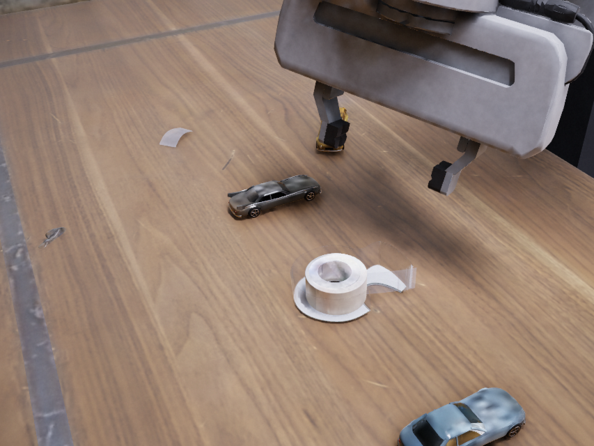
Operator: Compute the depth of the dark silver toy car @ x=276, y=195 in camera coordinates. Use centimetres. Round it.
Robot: 54 cm
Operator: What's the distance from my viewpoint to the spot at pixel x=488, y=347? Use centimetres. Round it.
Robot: 41 cm
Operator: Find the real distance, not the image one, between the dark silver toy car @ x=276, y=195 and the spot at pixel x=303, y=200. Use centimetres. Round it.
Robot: 3 cm
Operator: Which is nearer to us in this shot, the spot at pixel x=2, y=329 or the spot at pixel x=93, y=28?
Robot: The spot at pixel x=2, y=329
